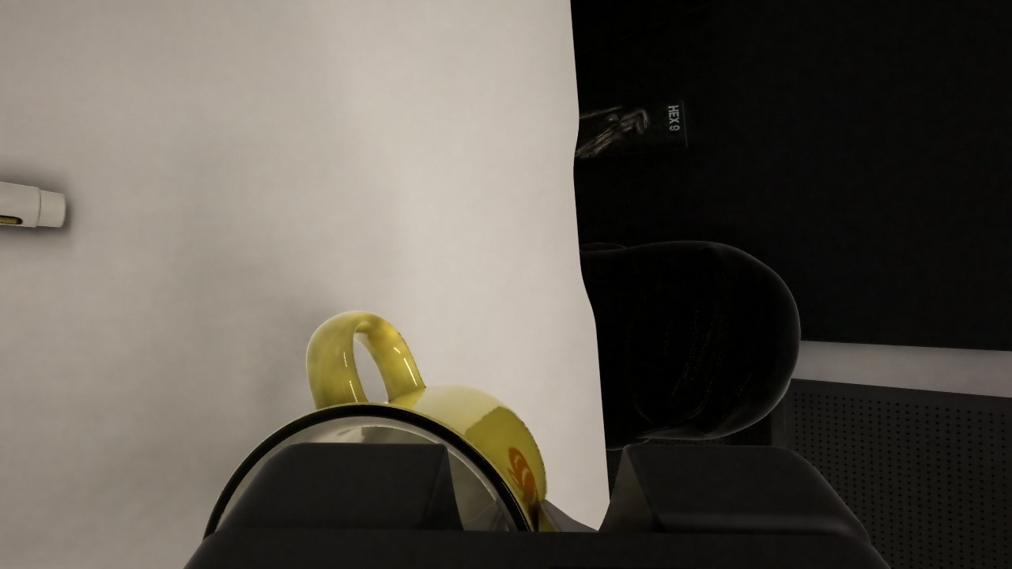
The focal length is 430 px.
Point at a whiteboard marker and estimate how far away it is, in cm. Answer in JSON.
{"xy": [29, 198], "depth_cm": 15.1}
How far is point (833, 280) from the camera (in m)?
0.644
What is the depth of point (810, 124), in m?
0.653
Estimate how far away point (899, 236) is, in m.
0.599
